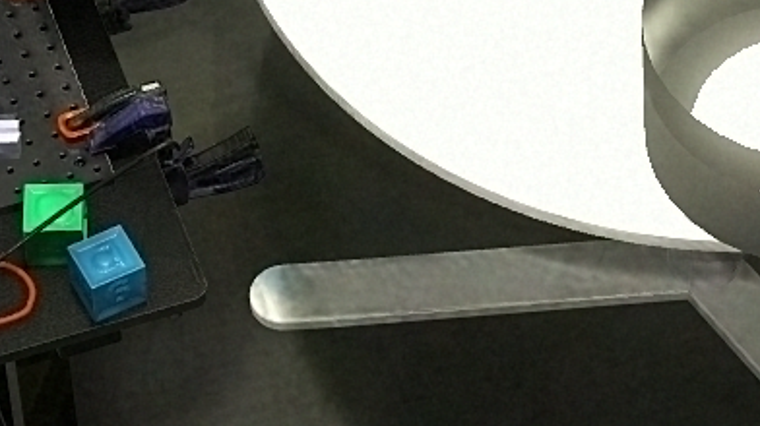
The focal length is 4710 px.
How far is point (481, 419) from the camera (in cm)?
508.5
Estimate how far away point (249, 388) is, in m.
5.107
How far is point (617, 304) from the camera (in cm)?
517.0
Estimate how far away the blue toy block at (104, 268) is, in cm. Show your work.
Real size ≈ 7.4 cm
Opposite edges: (91, 236), (123, 311)
Size in pixels = √((123 - 91)² + (311 - 236)²) = 82 px
Distance = focal length × real size / size in pixels = 4710 × 7.4 / 82 = 425.0 cm
